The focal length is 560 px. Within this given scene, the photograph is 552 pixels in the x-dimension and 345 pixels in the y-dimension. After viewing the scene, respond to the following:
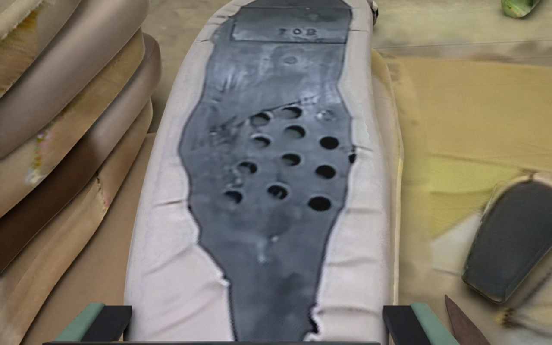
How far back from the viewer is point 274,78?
243mm

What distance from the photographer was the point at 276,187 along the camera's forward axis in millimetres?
190

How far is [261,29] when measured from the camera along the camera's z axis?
0.275 metres

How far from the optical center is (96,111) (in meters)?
0.243

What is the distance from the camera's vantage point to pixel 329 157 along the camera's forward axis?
202 millimetres

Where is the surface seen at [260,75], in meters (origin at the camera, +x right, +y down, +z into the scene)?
(-0.007, -0.042, 0.244)

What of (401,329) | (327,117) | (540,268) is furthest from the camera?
(540,268)

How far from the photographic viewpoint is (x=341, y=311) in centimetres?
15.3

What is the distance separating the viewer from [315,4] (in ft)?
0.962

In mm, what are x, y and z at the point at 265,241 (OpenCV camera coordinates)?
(-3, 21, 171)

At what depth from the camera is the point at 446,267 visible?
24.3 cm

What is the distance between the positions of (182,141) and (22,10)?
70 millimetres

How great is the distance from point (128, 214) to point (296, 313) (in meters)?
0.138

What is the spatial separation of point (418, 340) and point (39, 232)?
0.163 metres

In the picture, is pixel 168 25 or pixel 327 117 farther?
pixel 168 25

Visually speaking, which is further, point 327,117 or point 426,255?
point 426,255

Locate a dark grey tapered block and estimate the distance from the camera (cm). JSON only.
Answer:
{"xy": [523, 243], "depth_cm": 22.9}

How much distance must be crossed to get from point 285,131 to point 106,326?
0.102 meters
